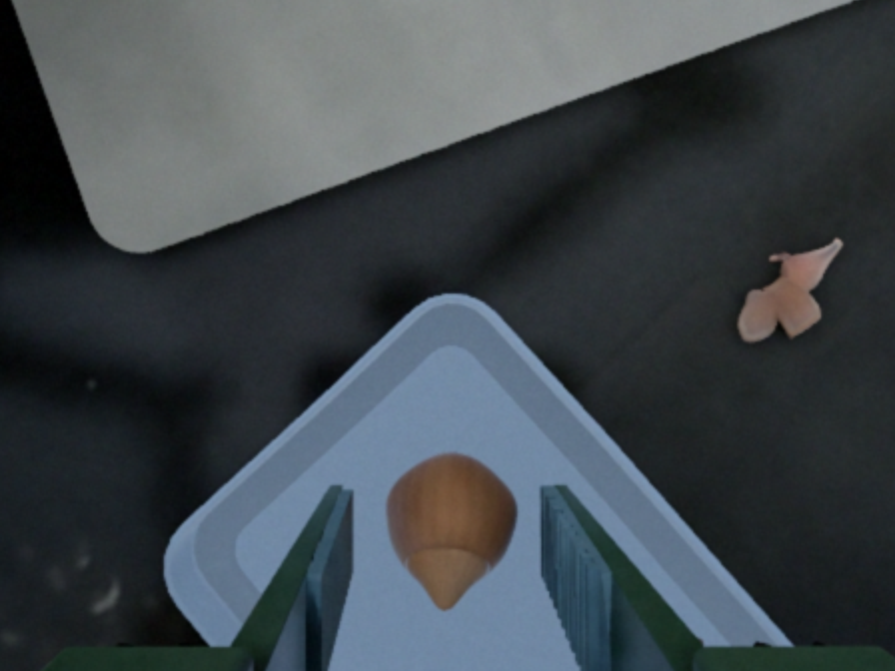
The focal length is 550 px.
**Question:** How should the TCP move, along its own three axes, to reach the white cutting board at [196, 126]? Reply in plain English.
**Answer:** For the jaws to reach the white cutting board at [196, 126], they need to travel 81 millimetres to the left, 119 millimetres up and 27 millimetres forward.

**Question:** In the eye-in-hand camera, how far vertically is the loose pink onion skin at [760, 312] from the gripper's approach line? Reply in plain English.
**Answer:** Viewed through the wrist-mounted camera, the loose pink onion skin at [760, 312] is displaced vertically from the gripper's boresight by 58 millimetres up.

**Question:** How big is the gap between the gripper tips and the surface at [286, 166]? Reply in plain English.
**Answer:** The straight-line distance between the gripper tips and the surface at [286, 166] is 121 millimetres.

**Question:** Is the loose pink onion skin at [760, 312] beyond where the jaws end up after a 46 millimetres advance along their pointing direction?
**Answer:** no

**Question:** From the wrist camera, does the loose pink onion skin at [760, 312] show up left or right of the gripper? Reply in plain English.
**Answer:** In the photo, the loose pink onion skin at [760, 312] is found to the right of the gripper.

